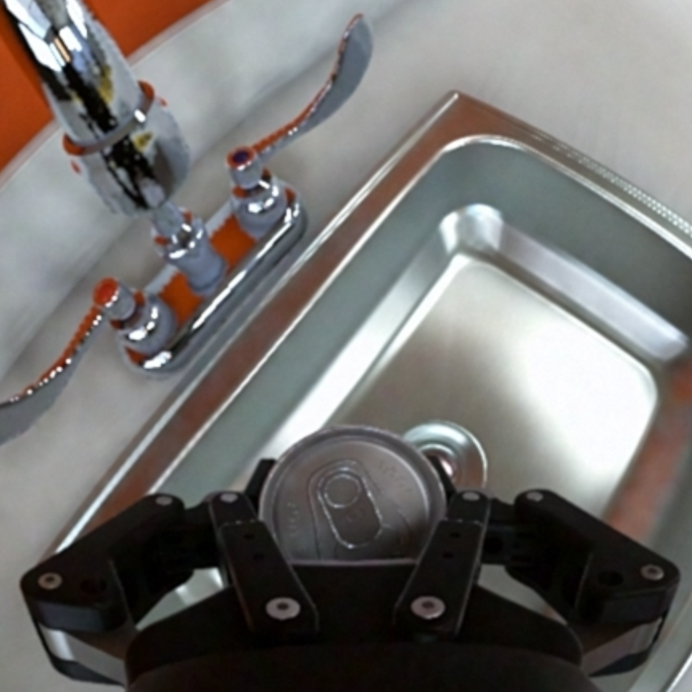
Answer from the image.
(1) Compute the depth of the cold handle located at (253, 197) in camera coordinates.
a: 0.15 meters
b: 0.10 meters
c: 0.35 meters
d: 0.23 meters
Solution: d: 0.23 meters
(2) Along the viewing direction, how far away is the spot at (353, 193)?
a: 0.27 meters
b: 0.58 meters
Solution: a: 0.27 meters
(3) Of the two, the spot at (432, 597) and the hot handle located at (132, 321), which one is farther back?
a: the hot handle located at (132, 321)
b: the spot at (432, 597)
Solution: a: the hot handle located at (132, 321)
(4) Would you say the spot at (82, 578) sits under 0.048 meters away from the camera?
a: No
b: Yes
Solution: a: No
